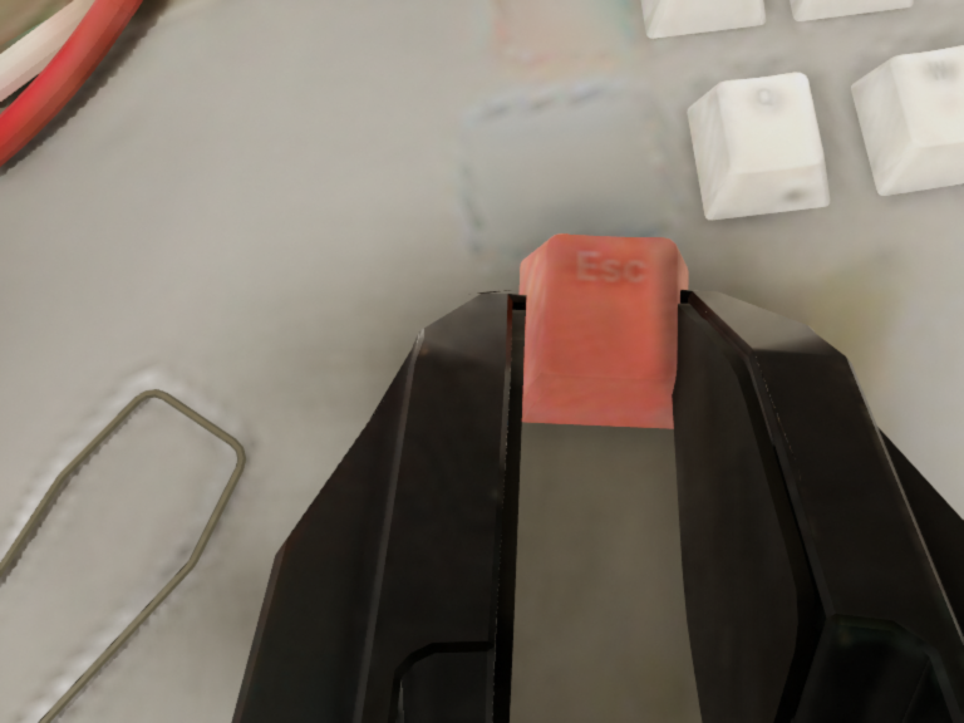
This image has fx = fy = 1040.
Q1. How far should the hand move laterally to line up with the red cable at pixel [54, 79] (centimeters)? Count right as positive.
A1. -7.9

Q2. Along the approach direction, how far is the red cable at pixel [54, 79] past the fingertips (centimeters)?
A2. 5.4

